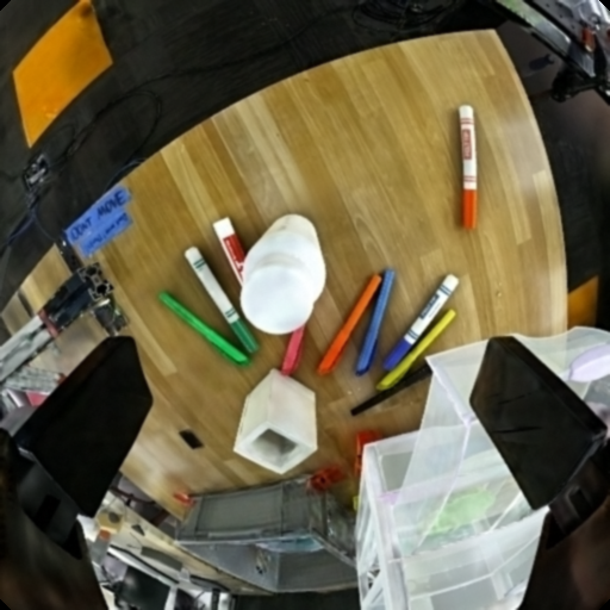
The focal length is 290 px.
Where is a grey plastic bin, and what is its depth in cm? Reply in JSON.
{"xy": [261, 508], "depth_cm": 41.3}
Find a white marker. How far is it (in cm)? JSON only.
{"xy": [223, 306], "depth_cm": 31.0}
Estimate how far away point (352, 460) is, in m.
0.429
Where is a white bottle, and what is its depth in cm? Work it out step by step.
Position in the image: (288, 240)
Opposite edges: (255, 244), (323, 263)
Span in pixels = sqrt((323 - 255)^2 + (263 - 244)^2) = 71 px
Real span: about 4.0 cm
Distance from the camera = focal length * real span / span in pixels = 290 * 4.0 / 71 = 16.3 cm
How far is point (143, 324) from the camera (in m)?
0.336
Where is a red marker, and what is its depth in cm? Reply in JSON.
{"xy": [231, 251], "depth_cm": 28.4}
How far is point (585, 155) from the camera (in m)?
0.830
